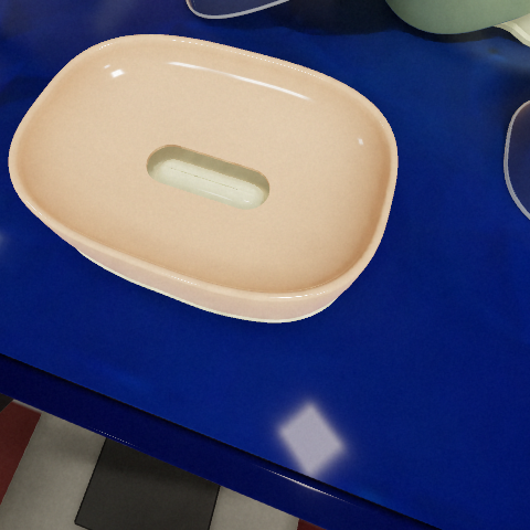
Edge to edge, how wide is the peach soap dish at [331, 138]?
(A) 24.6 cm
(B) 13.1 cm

(B)

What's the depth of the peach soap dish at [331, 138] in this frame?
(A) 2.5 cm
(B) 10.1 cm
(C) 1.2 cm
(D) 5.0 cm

(B)

